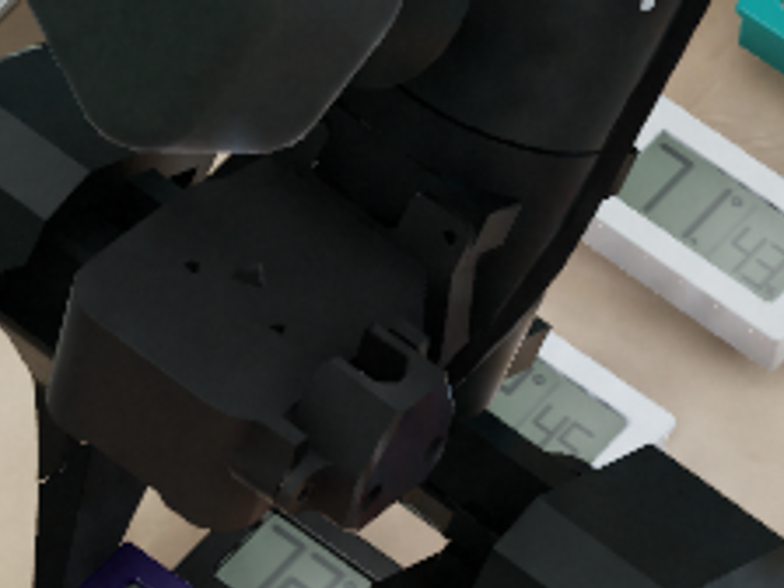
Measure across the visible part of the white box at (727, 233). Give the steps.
True size ≈ 3.4 cm
Opposite edges: (677, 307), (771, 171)
Apparent size = √((771 − 677)² + (307 − 171)²) = 165 px
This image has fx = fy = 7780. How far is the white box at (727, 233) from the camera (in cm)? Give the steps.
Depth = focal length × true size ÷ apparent size = 7780 × 3.4 ÷ 165 = 160.3 cm
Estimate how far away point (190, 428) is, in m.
1.397
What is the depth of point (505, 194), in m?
1.422
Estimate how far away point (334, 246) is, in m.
1.420
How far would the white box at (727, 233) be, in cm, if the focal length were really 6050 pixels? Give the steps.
Depth = focal length × true size ÷ apparent size = 6050 × 3.4 ÷ 165 = 124.7 cm
